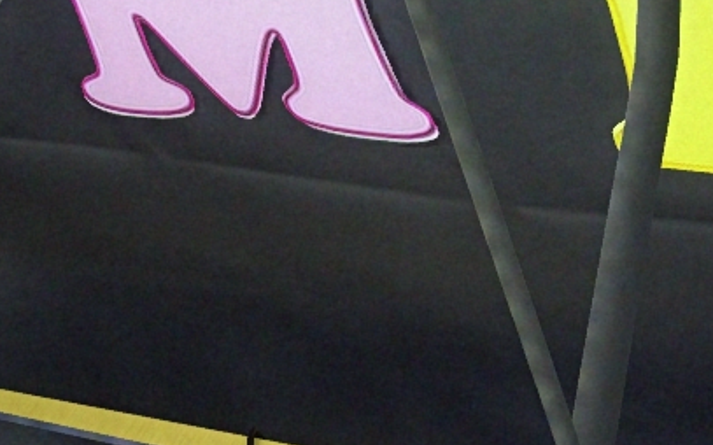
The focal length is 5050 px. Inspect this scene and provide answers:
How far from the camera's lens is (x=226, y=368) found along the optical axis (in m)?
4.927

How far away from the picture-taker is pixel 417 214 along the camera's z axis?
4.583 metres

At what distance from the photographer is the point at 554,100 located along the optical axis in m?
4.390

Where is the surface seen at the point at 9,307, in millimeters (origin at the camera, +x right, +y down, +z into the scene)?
(-341, 84, 4967)

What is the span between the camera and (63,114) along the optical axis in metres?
4.664

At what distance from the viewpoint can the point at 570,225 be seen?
177.74 inches

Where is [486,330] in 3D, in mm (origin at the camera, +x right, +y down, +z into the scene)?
(121, 100, 4702)

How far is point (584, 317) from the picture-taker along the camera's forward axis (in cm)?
462.6

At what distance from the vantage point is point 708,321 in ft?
14.976

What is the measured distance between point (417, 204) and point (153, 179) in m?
0.277

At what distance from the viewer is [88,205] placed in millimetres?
4773

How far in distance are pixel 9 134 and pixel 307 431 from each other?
470 mm

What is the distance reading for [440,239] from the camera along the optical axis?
4.603 meters

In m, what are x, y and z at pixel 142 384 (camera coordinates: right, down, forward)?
(-0.212, 0.161, 5.002)
